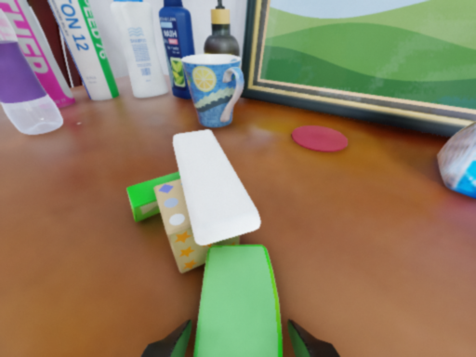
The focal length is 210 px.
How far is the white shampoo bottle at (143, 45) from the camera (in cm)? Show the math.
Physical span ≈ 7.0 cm
Opposite edges: (123, 50), (156, 43)
Span in the image = √((156 - 123)² + (50 - 43)²) = 34 px
Depth = focal length × physical span / span in the image = 210 × 7.0 / 34 = 43.2 cm
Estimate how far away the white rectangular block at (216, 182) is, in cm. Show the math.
Physical span ≈ 4.1 cm
Opposite edges: (184, 191), (238, 177)
Span in the image = √((238 - 184)² + (191 - 177)²) = 56 px
Depth = focal length × physical span / span in the image = 210 × 4.1 / 56 = 15.4 cm
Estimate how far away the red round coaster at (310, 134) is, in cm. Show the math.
Physical span ≈ 8.8 cm
Opposite edges: (291, 134), (347, 143)
Span in the image = √((347 - 291)² + (143 - 134)²) = 57 px
Depth = focal length × physical span / span in the image = 210 × 8.8 / 57 = 32.4 cm
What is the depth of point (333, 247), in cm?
18.3
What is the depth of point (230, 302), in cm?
12.8
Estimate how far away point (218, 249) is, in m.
0.158
